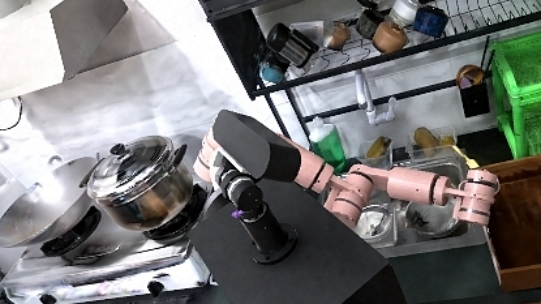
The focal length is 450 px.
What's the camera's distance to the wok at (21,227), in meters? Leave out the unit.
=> 1.67
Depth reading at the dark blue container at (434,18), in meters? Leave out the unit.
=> 1.00
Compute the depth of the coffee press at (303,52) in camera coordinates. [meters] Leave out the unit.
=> 1.13
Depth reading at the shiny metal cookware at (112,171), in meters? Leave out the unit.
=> 1.35
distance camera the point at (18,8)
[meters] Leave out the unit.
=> 1.38
